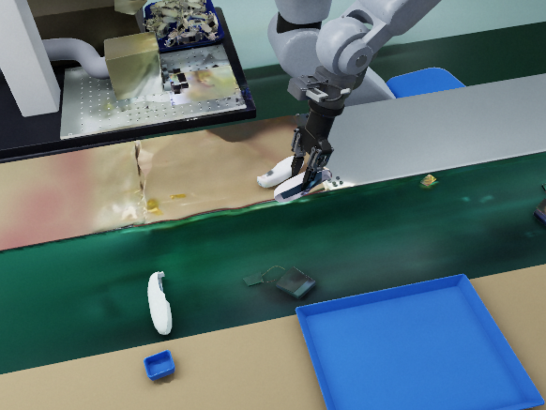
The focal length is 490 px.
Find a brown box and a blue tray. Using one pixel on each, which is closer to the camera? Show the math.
Brown box: pixel (135, 61), depth ≈ 132.5 cm
Blue tray: pixel (439, 383), depth ≈ 83.3 cm
Compare the depths: 83.3 < 132.5
Closer to the camera: blue tray
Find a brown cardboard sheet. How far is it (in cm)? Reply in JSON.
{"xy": [96, 195], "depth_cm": 118.7}
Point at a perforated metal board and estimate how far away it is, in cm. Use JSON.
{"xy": [220, 92], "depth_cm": 138.9}
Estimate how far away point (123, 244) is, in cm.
109.3
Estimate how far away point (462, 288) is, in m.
0.948
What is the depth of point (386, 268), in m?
1.009
